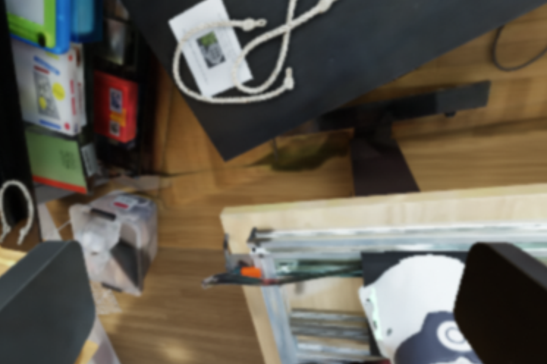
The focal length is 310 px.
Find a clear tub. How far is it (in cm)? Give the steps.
Location: (109, 267)
Endpoints: (112, 191), (112, 290)
Span in the image = 290 - 191 = 99 px
Actual span: about 50.1 cm
Distance from the camera = focal length * actual span / span in the image = 310 * 50.1 / 99 = 156.9 cm
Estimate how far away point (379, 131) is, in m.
1.043
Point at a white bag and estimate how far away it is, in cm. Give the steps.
Location: (101, 228)
Endpoints: (84, 231), (118, 239)
Span in the image = sqrt((118 - 84)^2 + (239 - 231)^2) = 35 px
Actual span: about 16.0 cm
Distance from the camera = focal length * actual span / span in the image = 310 * 16.0 / 35 = 141.7 cm
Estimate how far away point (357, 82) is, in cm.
64.2
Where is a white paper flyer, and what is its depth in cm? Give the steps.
Location: (220, 41)
Endpoints: (190, 69), (240, 49)
Span in the image = sqrt((240 - 190)^2 + (69 - 49)^2) = 54 px
Actual span: about 12.4 cm
Distance from the camera = focal length * actual span / span in the image = 310 * 12.4 / 54 = 71.2 cm
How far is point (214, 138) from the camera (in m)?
0.780
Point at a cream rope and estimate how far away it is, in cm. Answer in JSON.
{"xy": [292, 24], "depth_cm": 60.0}
